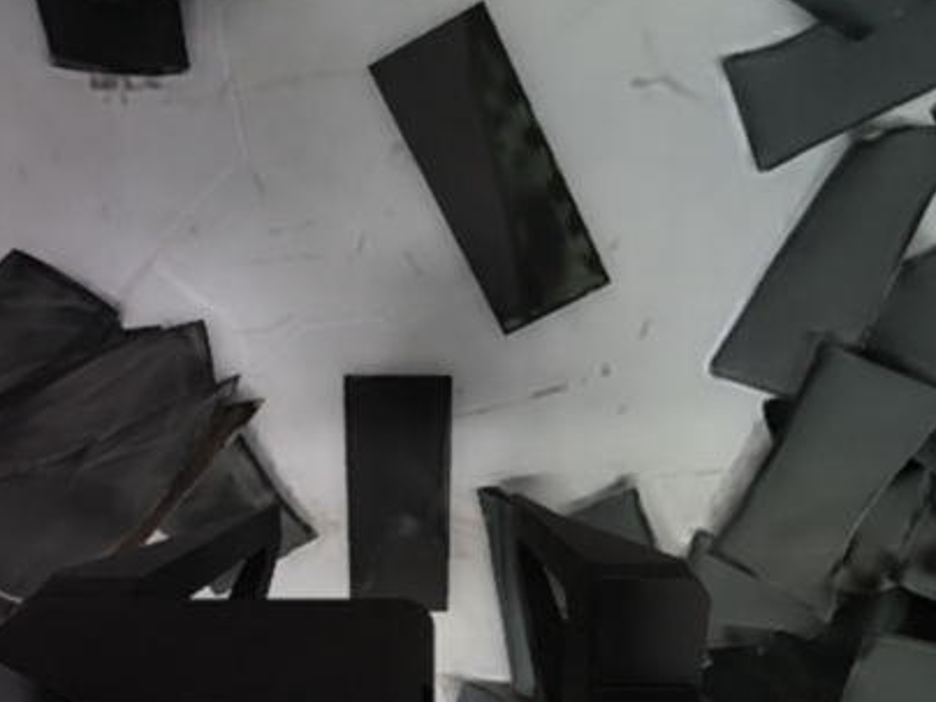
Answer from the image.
### The surface at (913, 214) left of the gripper? Reply YES or NO.
NO

### Camera view: the surface at (163, 399) left or right of the gripper?
Left

### Quick check: fingertips to the surface at (913, 214), along the approach axis, how far?
52 millimeters

